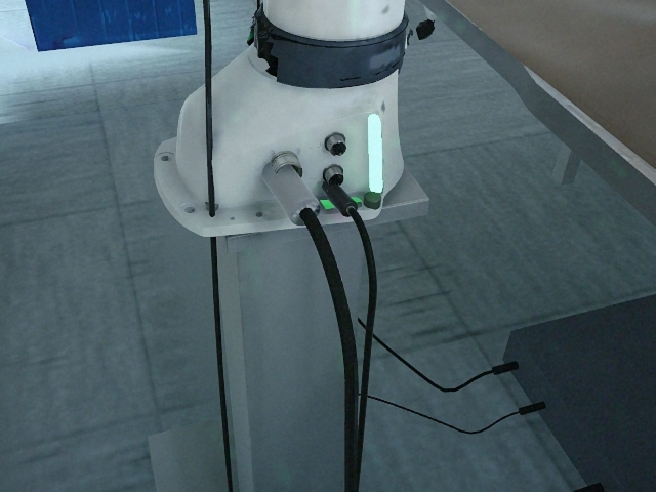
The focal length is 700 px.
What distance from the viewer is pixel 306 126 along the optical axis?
539 millimetres

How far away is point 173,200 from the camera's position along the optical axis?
57.4 cm

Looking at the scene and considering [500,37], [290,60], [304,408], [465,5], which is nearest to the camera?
[290,60]

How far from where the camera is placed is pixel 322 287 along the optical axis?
0.67m

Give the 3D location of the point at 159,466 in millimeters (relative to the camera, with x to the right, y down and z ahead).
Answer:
(-263, 345, 1096)

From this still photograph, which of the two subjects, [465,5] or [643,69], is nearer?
[643,69]

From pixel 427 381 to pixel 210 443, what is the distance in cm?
39.7

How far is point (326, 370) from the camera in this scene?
0.75 meters

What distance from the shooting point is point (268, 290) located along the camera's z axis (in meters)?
0.64

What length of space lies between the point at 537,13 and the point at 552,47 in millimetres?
70

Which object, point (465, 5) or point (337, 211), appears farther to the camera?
point (465, 5)

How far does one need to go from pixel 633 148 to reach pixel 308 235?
264mm

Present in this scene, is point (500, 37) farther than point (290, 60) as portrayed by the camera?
Yes

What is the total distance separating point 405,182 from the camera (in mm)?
641

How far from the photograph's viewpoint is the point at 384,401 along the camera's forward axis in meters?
1.23

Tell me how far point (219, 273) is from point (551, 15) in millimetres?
418

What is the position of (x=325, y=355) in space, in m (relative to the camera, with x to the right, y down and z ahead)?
(-0.003, 0.114, 0.733)

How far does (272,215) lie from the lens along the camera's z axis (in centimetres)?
56.4

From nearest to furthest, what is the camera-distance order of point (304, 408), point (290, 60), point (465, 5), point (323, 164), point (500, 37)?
point (290, 60) < point (323, 164) < point (500, 37) < point (465, 5) < point (304, 408)

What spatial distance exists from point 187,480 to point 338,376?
1.466 feet

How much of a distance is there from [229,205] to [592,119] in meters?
0.28

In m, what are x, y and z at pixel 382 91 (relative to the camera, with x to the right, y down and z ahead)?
(0.043, -0.121, 0.552)

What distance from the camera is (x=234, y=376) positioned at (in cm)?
82.0
